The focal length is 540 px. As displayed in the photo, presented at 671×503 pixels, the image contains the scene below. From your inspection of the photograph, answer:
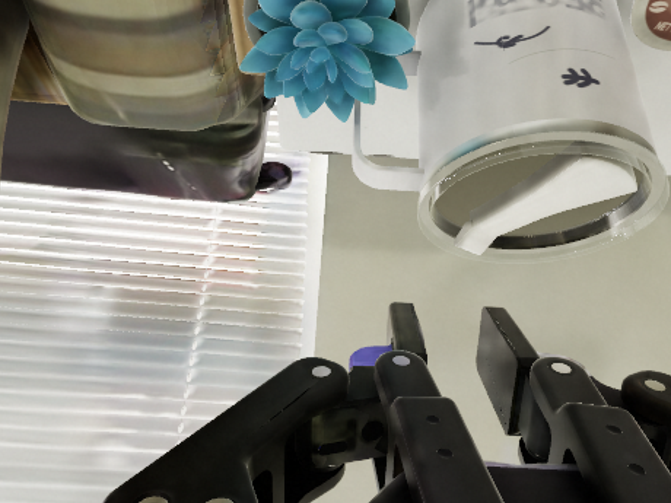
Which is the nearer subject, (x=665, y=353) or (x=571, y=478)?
(x=571, y=478)

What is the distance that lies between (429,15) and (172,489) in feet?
0.713

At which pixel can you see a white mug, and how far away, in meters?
(525, 59), 0.189 meters

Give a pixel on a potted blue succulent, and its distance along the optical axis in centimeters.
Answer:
(296, 10), 16.4 centimeters

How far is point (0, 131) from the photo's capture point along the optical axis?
326mm

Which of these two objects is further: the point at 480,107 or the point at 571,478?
the point at 480,107

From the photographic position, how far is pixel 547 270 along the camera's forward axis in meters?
0.756

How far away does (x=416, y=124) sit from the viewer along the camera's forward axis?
0.322m

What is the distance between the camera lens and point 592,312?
73.1cm

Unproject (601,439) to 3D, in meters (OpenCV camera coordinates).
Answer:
(0.044, 0.031, 0.089)

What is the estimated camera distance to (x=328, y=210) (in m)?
0.781

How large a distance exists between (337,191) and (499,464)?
0.712 m

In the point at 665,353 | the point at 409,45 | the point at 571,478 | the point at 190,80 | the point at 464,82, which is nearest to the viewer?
the point at 571,478

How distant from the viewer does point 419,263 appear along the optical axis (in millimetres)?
751

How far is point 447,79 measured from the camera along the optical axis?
20.9cm

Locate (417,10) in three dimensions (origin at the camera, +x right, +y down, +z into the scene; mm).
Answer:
(38, -112, 250)

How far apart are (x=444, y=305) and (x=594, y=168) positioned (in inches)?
21.71

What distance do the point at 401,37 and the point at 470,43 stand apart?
0.045 meters

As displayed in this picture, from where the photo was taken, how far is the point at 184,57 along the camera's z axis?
34.7 cm
